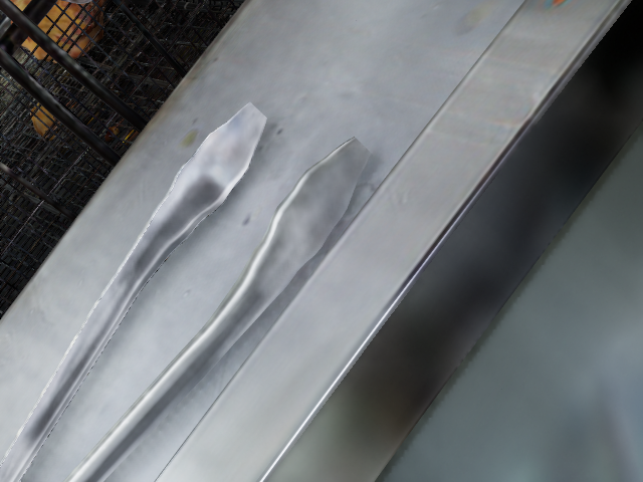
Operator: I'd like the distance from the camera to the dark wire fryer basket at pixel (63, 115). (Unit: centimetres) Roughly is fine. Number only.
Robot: 91
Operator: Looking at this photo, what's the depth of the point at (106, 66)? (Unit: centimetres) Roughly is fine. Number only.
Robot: 108
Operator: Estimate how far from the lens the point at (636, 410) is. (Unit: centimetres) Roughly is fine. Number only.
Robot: 74
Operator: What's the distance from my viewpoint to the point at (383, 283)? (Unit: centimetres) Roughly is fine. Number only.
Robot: 67
